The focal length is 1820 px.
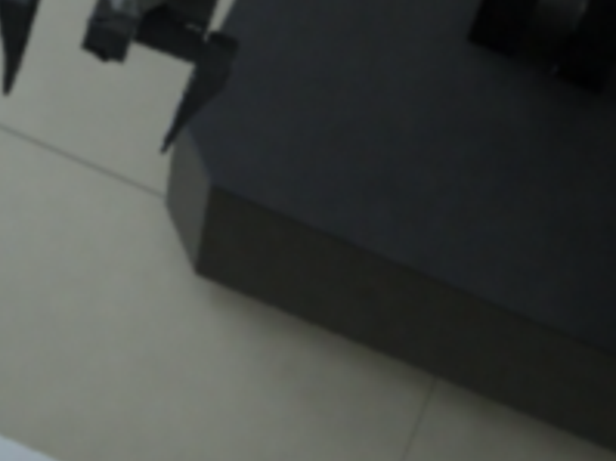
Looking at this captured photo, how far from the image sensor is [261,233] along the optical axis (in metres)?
1.782

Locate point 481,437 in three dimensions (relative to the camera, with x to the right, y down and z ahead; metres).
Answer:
(0.183, 0.219, 1.923)

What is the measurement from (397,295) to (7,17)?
0.786 m

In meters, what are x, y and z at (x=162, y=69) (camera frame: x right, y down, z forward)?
(-0.165, -0.183, 2.065)

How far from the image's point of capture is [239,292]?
191.9 cm

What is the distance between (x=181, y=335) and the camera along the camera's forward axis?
1929 mm

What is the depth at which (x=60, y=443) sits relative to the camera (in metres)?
1.860

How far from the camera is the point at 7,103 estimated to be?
6.631 ft

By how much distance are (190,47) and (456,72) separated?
2.596ft

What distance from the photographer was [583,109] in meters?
1.826

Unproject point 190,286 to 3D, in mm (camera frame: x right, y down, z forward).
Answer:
(-127, 60, 1954)

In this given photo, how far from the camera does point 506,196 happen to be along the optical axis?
1773mm

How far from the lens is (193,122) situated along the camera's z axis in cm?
176.4

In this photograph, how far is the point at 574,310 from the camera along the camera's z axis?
5.672ft
